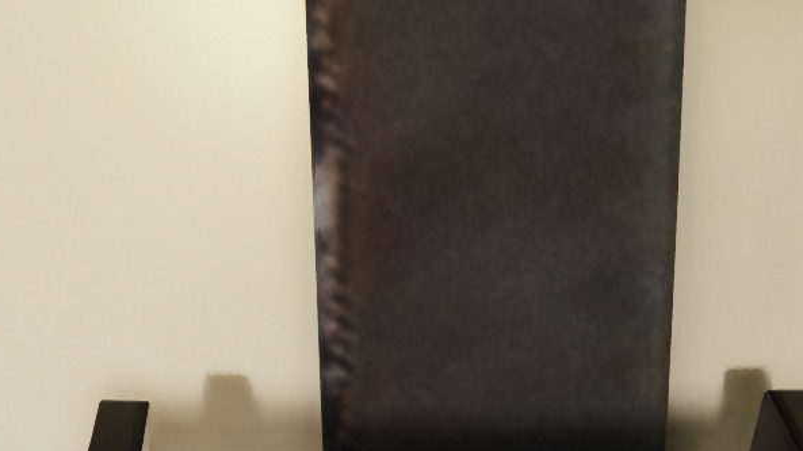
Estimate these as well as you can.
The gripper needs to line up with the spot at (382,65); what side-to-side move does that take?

left: 12 millimeters

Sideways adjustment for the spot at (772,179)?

right: 51 millimeters

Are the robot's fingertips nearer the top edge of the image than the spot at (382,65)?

no

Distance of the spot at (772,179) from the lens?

around 157 millimeters

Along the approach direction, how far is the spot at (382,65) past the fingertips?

around 11 millimeters

